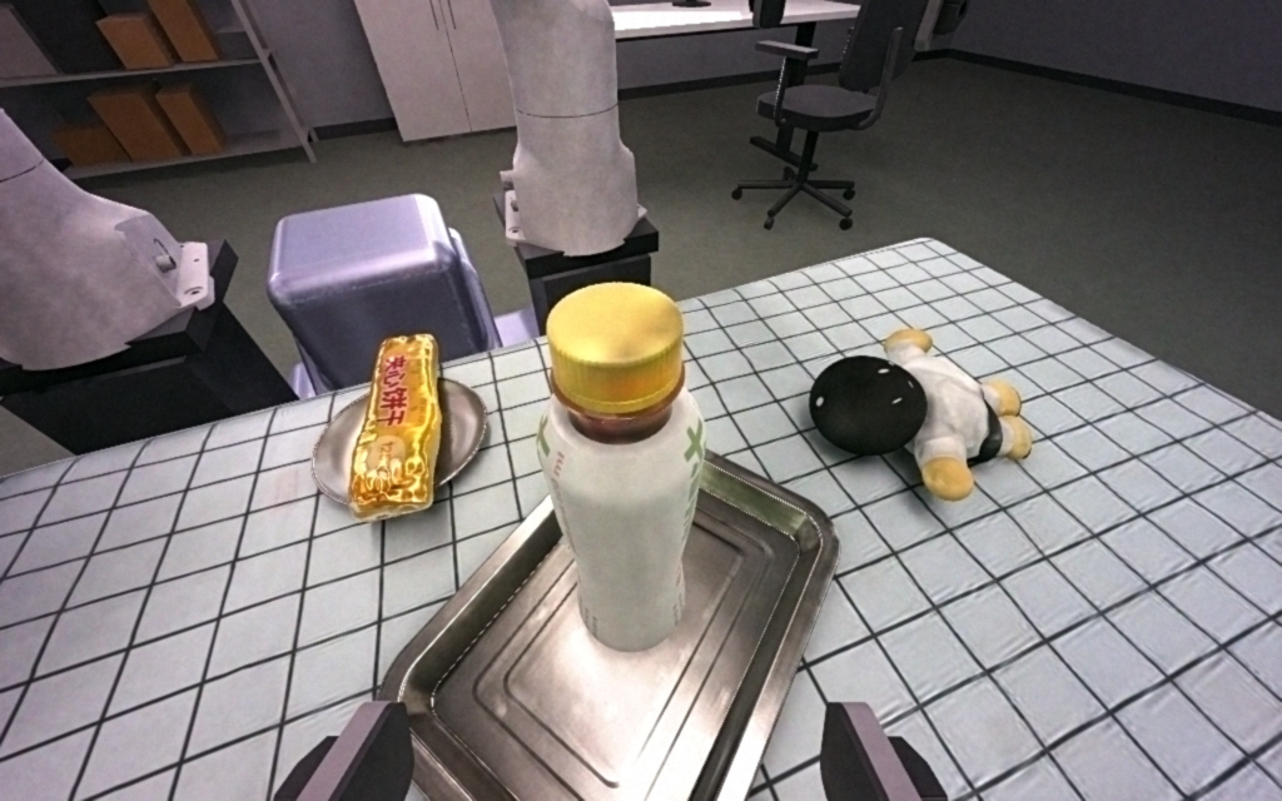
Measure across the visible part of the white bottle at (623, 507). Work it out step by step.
Physical span ≈ 5.2 cm
Edge pixels: (554, 511), (695, 504)
Span in the image = √((695 − 554)² + (511 − 504)²) = 141 px
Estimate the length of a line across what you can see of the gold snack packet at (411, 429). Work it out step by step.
Physical span ≈ 5.0 cm
Edge pixels: (363, 424), (440, 433)
Span in the image = √((440 − 363)² + (433 − 424)²) = 78 px
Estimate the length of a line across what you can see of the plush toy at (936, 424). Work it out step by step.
Physical span ≈ 12.9 cm
Edge pixels: (836, 361), (991, 459)
Span in the image = √((991 − 836)² + (459 − 361)²) = 183 px
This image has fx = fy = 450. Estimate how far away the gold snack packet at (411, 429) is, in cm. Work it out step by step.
Distance = focal length × physical span / span in the image = 450 × 5.0 / 78 = 28.8 cm
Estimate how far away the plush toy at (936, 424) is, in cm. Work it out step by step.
Distance = focal length × physical span / span in the image = 450 × 12.9 / 183 = 31.7 cm
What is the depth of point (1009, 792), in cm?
21.7
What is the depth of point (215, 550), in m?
0.306
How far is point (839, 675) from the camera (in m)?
0.252
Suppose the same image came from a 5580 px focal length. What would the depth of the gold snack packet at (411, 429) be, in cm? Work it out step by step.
Distance = focal length × physical span / span in the image = 5580 × 5.0 / 78 = 357.7 cm
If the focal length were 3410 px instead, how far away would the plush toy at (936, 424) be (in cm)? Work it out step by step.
Distance = focal length × physical span / span in the image = 3410 × 12.9 / 183 = 240.4 cm
